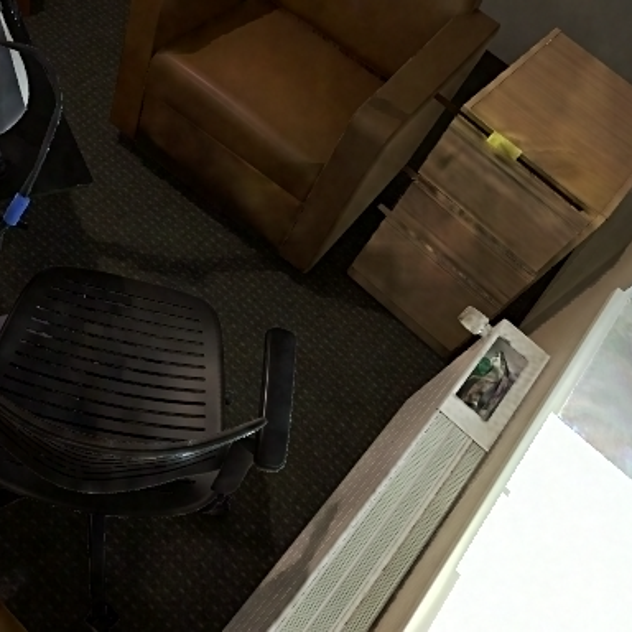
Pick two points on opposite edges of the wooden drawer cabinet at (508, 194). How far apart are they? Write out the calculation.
True size ≈ 40.3 cm
Edge pixels: (442, 136), (571, 250)
Size in pixels = √((571 - 442)² + (250 - 136)²) = 172 px
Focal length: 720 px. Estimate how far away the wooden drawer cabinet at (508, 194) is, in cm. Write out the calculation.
Depth = focal length · true size / size in pixels = 720 · 40.3 / 172 = 168.7 cm
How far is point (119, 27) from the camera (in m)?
2.57
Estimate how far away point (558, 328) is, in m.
1.69
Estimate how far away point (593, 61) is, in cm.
189.8
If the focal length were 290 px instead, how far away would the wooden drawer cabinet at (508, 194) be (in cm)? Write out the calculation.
Depth = focal length · true size / size in pixels = 290 · 40.3 / 172 = 67.9 cm
